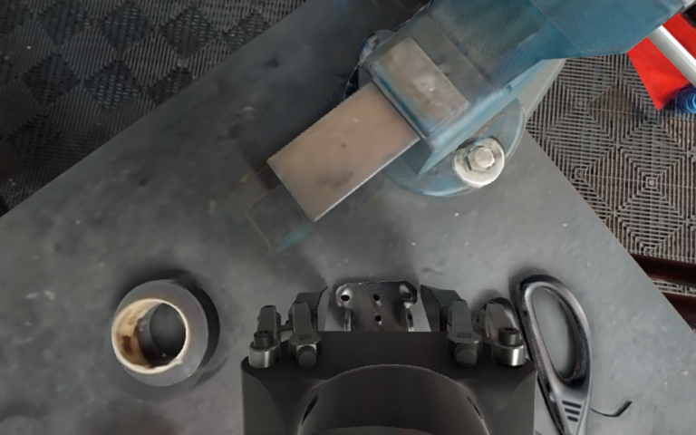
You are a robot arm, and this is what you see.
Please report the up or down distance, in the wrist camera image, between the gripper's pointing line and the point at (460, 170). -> 7.4 centimetres up
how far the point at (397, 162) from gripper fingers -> 8.0 centimetres
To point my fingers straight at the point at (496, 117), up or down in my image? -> up
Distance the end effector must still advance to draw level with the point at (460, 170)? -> 0.7 centimetres
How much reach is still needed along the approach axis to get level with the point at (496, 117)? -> 1.5 centimetres
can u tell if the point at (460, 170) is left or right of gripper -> right
